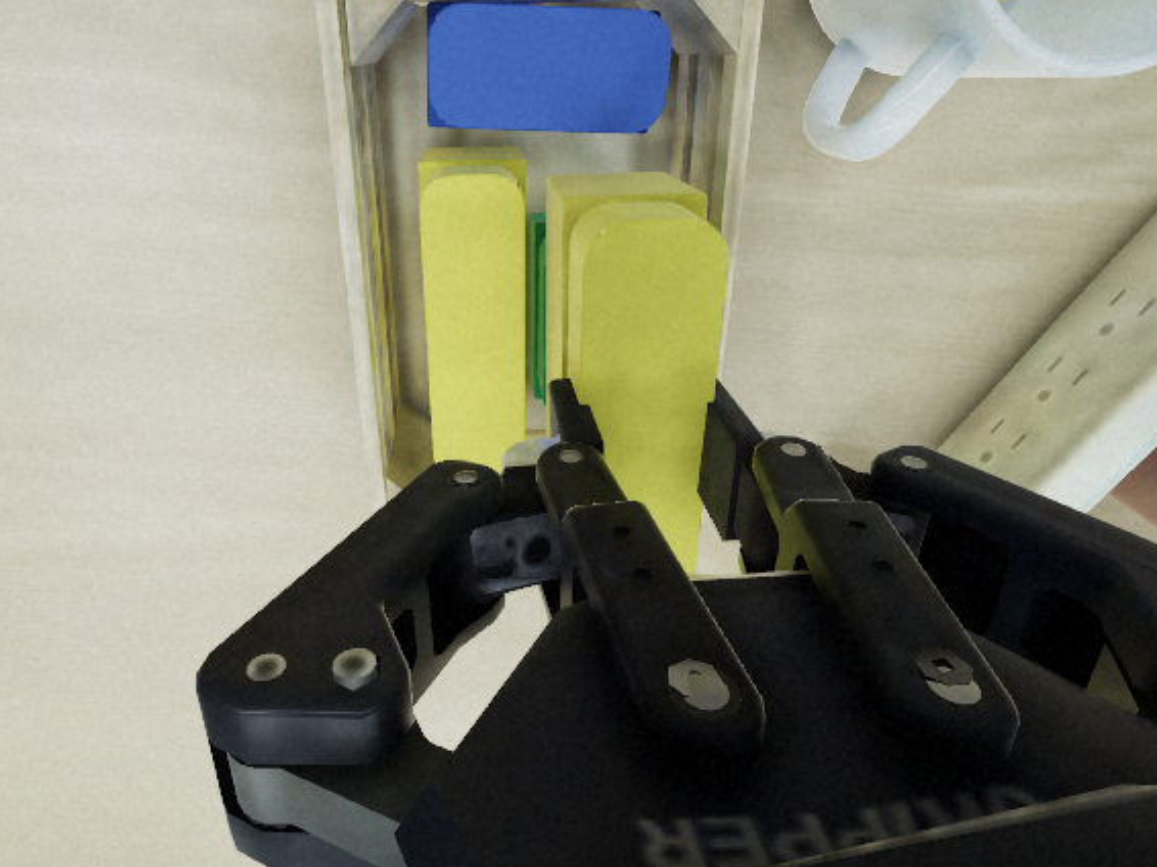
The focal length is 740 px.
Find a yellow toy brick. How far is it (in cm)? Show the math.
Location: (477, 279)
Edge pixels: (425, 310), (525, 310)
Size in pixels = 525 - 425 = 100 px
Physical size ≈ 2.8 cm
Distance from the camera = focal length · physical size / size in pixels = 740 · 2.8 / 100 = 20.7 cm
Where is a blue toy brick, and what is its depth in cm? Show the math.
Location: (483, 60)
Edge pixels: (427, 64), (668, 72)
Size in pixels = √((668 - 427)² + (72 - 64)²) = 241 px
Physical size ≈ 6.0 cm
Distance from the camera = focal length · physical size / size in pixels = 740 · 6.0 / 241 = 18.4 cm
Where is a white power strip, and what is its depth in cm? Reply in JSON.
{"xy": [1106, 358], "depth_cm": 25.4}
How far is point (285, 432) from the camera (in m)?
0.292
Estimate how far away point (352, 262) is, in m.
0.205
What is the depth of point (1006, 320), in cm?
28.2
